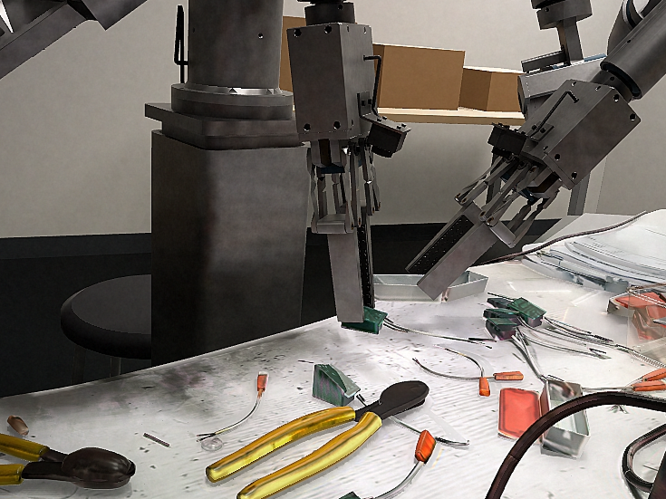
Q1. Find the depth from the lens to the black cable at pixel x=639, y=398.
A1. 312 millimeters

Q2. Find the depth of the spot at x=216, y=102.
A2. 726 millimeters

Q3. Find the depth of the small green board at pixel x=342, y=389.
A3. 518 millimeters

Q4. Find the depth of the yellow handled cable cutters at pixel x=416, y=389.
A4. 537 millimeters

